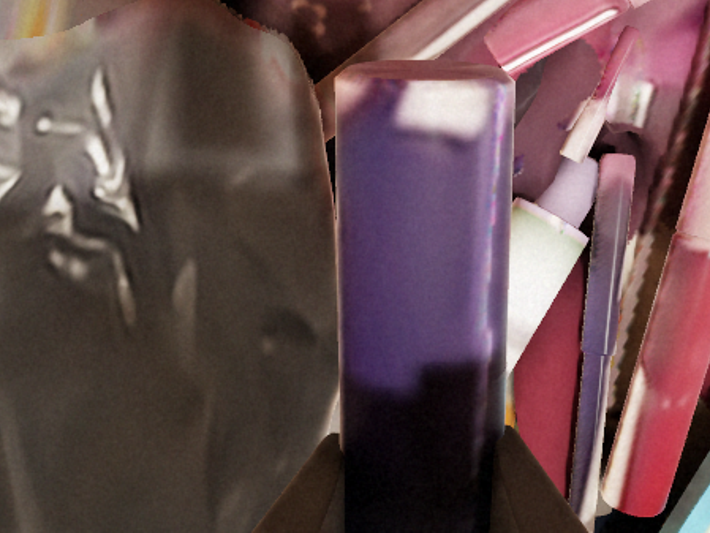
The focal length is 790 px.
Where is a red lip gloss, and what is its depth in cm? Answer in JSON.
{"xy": [680, 326], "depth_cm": 18.7}
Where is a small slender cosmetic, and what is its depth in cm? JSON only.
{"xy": [579, 147], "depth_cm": 20.1}
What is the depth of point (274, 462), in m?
0.169
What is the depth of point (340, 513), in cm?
9.9
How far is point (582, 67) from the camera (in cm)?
20.0
